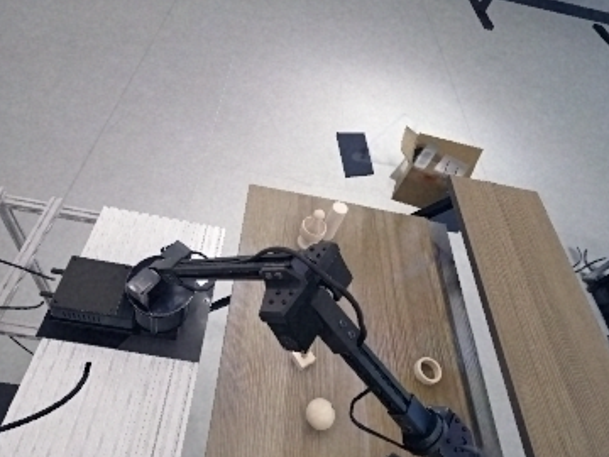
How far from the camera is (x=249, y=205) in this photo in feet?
2.715

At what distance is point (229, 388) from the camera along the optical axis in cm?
60.3

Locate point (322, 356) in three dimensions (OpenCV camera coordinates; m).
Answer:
(0.026, 0.209, 0.674)

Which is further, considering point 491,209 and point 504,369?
point 491,209

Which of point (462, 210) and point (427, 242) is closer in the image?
point (462, 210)

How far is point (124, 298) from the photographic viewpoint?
580mm

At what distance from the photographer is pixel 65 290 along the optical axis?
55.8 centimetres

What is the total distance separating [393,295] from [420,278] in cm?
7.8

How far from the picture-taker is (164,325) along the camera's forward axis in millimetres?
590

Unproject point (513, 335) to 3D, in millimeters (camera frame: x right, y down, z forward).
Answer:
(300, 156, 630)

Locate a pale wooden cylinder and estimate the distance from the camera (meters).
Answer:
(334, 220), 0.773 meters

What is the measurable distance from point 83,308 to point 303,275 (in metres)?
0.365

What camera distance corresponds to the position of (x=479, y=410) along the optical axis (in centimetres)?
69.5

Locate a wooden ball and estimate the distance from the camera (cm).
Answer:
(318,417), 57.8 cm

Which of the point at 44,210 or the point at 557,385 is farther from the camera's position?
the point at 44,210

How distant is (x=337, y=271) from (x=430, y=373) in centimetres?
39.8

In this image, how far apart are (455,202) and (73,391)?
2.305ft

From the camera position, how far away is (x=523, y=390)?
57.9 cm

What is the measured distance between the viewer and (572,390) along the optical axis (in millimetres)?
600
